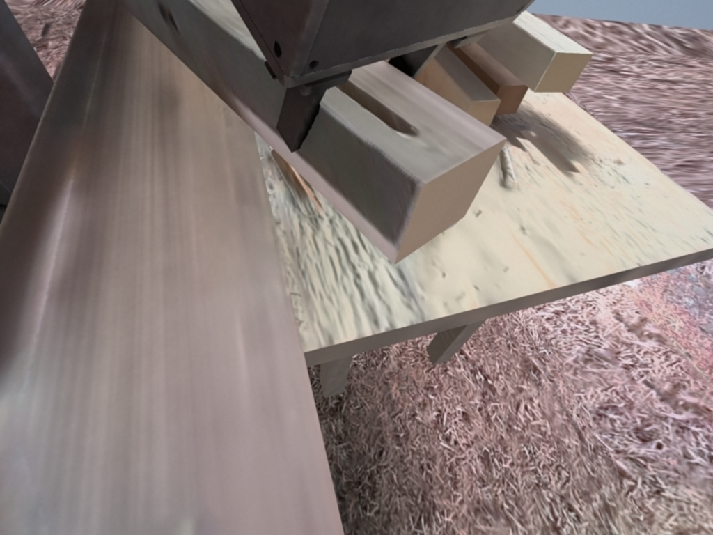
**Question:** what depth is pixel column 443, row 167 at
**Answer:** The distance from the camera to pixel column 443, row 167 is 6.5 in.

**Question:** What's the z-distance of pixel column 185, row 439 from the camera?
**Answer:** Pixel column 185, row 439 appears at a camera distance of 6.2 in.

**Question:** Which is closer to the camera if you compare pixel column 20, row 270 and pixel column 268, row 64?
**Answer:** When pixel column 20, row 270 and pixel column 268, row 64 are compared by distance to the camera, the closer is pixel column 268, row 64.

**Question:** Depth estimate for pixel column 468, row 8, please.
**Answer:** From the viewpoint of this photo, pixel column 468, row 8 is 5.8 in away.

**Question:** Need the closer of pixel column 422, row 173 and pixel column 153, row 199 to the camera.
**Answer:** Between pixel column 153, row 199 and pixel column 422, row 173, the nearer to the camera turns out to be pixel column 422, row 173.

